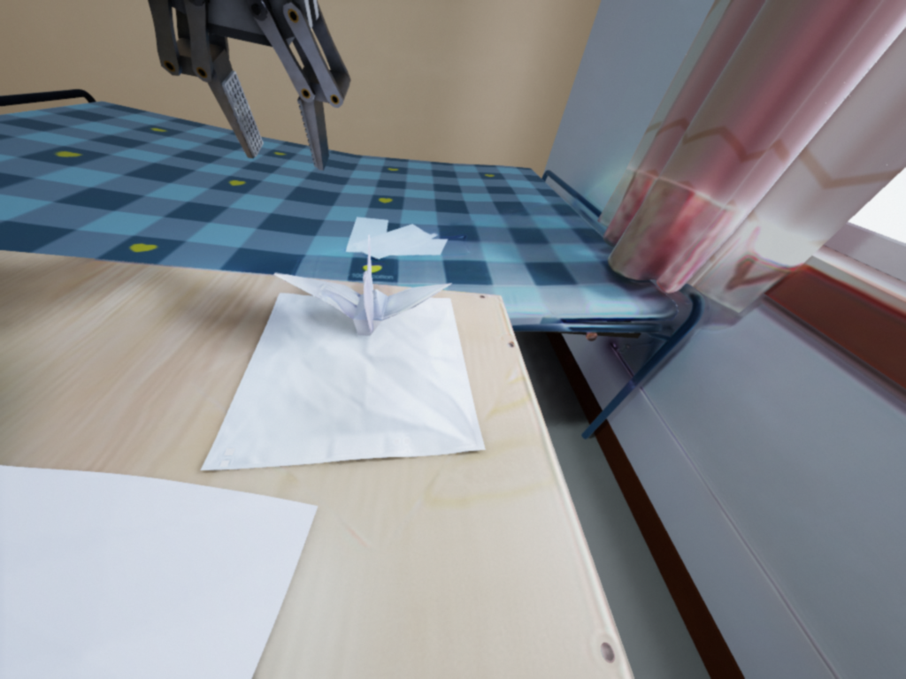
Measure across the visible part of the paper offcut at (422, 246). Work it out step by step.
True size ≈ 14.8 cm
Endpoints: (386, 246), (443, 246)
Size in the image = 443 - 386 = 57 px
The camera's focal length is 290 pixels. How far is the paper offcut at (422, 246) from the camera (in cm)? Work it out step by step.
Depth = focal length · true size / size in the image = 290 · 14.8 / 57 = 75.3 cm
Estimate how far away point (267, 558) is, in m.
0.177
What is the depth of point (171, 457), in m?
0.210
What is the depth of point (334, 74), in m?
0.221
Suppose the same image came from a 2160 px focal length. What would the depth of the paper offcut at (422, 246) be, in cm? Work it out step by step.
Depth = focal length · true size / size in the image = 2160 · 14.8 / 57 = 560.8 cm
